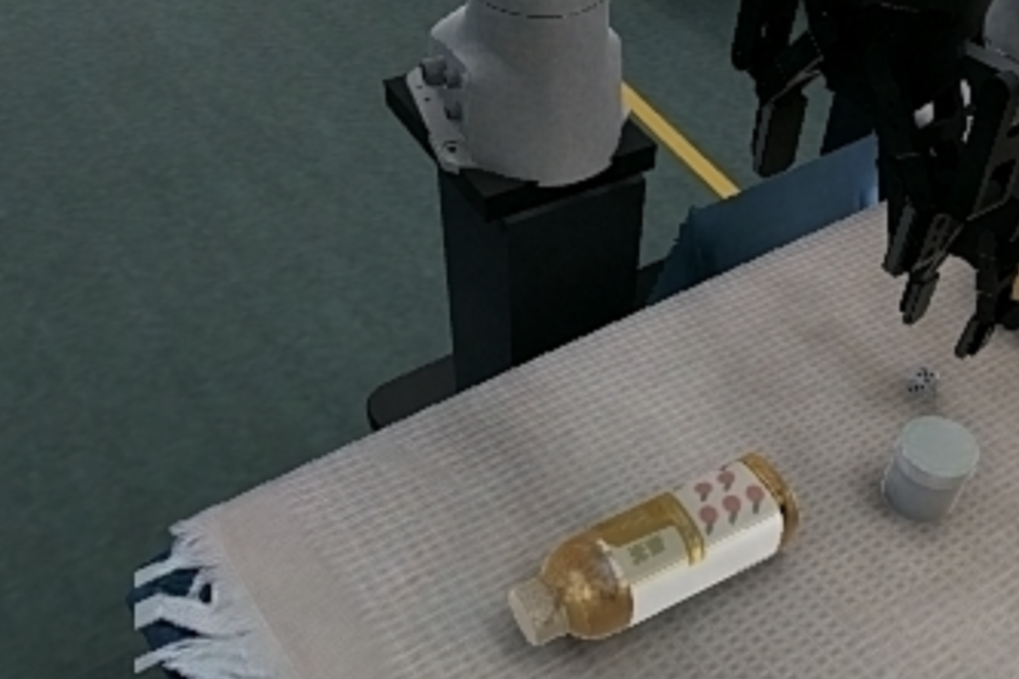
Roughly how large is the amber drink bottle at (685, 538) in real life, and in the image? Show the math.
True span ≈ 15.6 cm
Opposite edges: (560, 601), (789, 487)
Span in pixels = √((789 − 560)² + (601 − 487)²) = 256 px
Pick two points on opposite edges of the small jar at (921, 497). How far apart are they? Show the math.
True span ≈ 4.8 cm
Opposite edges: (881, 481), (951, 509)
Span in pixels = √((951 − 881)² + (509 − 481)²) = 75 px
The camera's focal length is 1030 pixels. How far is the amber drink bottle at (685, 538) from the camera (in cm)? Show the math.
Depth = focal length × true span ÷ span in pixels = 1030 × 15.6 ÷ 256 = 62.8 cm
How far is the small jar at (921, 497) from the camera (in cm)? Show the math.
Depth = focal length × true span ÷ span in pixels = 1030 × 4.8 ÷ 75 = 65.9 cm
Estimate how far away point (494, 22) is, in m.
0.79
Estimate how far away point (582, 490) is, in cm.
68.4
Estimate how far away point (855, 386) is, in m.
0.76
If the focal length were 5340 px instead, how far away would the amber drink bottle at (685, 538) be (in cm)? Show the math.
Depth = focal length × true span ÷ span in pixels = 5340 × 15.6 ÷ 256 = 325.4 cm
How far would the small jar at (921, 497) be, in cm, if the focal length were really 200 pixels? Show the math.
Depth = focal length × true span ÷ span in pixels = 200 × 4.8 ÷ 75 = 12.8 cm
